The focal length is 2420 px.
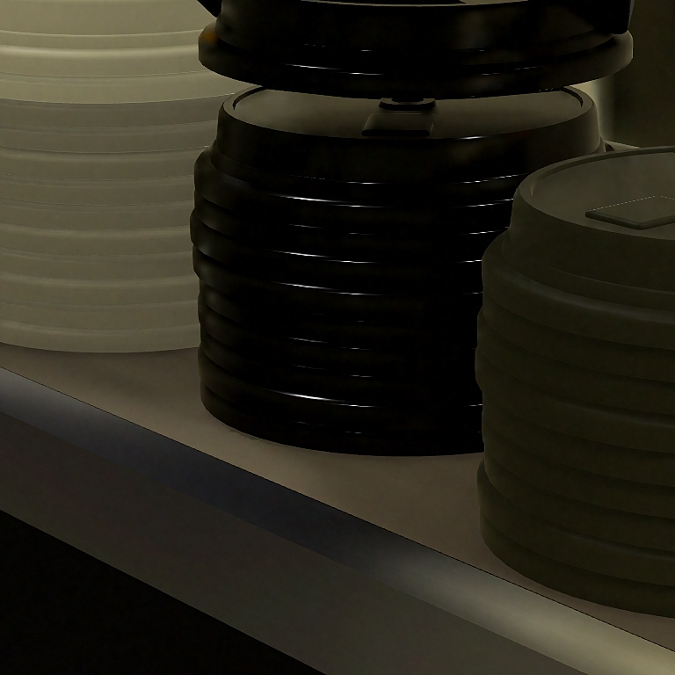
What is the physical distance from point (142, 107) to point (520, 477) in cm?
16.4

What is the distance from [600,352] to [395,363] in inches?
3.50

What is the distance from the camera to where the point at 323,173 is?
0.491 meters

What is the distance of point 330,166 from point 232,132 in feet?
0.097

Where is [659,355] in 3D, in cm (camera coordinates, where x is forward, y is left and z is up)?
(40.5, -5.4, -0.3)

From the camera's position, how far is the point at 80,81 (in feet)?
1.818

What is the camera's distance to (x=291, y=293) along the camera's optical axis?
19.46 inches

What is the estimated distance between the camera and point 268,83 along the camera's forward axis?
1.603ft

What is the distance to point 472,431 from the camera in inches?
19.63

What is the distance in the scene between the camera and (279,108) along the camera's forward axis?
523 millimetres

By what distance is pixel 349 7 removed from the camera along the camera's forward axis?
482 mm

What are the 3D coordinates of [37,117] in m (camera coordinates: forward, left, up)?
(0.558, 0.069, 0.051)

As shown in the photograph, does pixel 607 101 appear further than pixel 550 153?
Yes

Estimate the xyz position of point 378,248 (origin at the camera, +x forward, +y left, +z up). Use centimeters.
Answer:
(48.7, -0.8, 1.8)

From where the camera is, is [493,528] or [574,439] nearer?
[574,439]

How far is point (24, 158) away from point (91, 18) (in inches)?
1.45

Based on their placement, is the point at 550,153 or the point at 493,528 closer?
the point at 493,528

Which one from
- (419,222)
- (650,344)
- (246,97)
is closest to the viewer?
(650,344)

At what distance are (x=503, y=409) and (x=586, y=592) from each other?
3.7 centimetres

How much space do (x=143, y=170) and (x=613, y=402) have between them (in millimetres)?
181

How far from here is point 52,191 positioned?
1.846ft

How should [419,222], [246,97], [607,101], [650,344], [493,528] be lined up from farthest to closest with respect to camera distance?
1. [607,101]
2. [246,97]
3. [419,222]
4. [493,528]
5. [650,344]

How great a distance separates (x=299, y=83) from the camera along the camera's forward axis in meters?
0.484
